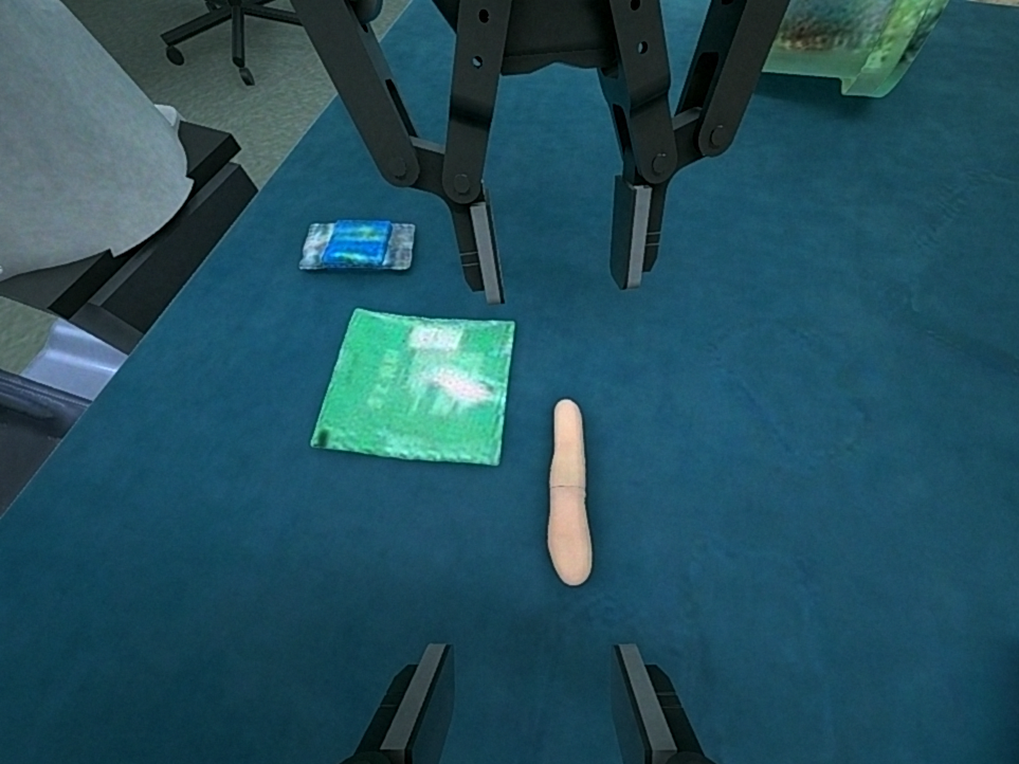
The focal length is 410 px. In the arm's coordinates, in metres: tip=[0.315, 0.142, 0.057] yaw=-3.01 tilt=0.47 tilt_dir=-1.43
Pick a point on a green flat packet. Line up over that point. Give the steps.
Green flat packet: pixel (412, 393)
Going straight down, the gripper lands at: (535, 652)
Gap right in the image ≈ -0.068 m
Gap up in the image ≈ 0.121 m
Image right, in the arm's axes = (cos(yaw), sin(yaw)) = (cos(-3.01), sin(-3.01)) = (-0.991, -0.131)
Image up, in the arm's axes = (-sin(yaw), cos(yaw)) = (0.131, -0.991)
Move = gap right × image right + gap up × image up = -0.068 × (-0.991, -0.131) + 0.121 × (0.131, -0.991) = (0.083, -0.111) m
Target = tip + move = (0.315, 0.142) + (0.083, -0.111) = (0.398, 0.031) m
Length of the move = √(0.083² + (-0.111)²) = 0.139 m
Lined up before the move (within 0.02 m)? 0.139 ≥ 0.02, so no
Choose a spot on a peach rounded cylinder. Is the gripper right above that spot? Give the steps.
Peach rounded cylinder: pixel (569, 415)
Going straight down, the gripper lands at: (535, 652)
Gap right in the image ≈ 0.016 m
Gap up in the image ≈ 0.105 m
Image right, in the arm's axes = (cos(yaw), sin(yaw)) = (cos(-3.01), sin(-3.01)) = (-0.991, -0.131)
Image up, in the arm's axes = (-sin(yaw), cos(yaw)) = (0.131, -0.991)
Move = gap right × image right + gap up × image up = 0.016 × (-0.991, -0.131) + 0.105 × (0.131, -0.991) = (-0.002, -0.106) m
Target = tip + move = (0.315, 0.142) + (-0.002, -0.106) = (0.313, 0.036) m
Length of the move = √((-0.002)² + (-0.106)²) = 0.106 m
Lined up (within 0.02 m)? 0.106 ≥ 0.02, so no
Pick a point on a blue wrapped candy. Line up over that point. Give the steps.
Blue wrapped candy: pixel (384, 250)
Going straight down, the gripper lands at: (535, 652)
Gap right in the image ≈ -0.098 m
Gap up in the image ≈ 0.221 m
Image right, in the arm's axes = (cos(yaw), sin(yaw)) = (cos(-3.01), sin(-3.01)) = (-0.991, -0.131)
Image up, in the arm's axes = (-sin(yaw), cos(yaw)) = (0.131, -0.991)
Move = gap right × image right + gap up × image up = -0.098 × (-0.991, -0.131) + 0.221 × (0.131, -0.991) = (0.126, -0.206) m
Target = tip + move = (0.315, 0.142) + (0.126, -0.206) = (0.441, -0.064) m
Length of the move = √(0.126² + (-0.206)²) = 0.241 m
Lined up before the move (within 0.02 m)? 0.241 ≥ 0.02, so no
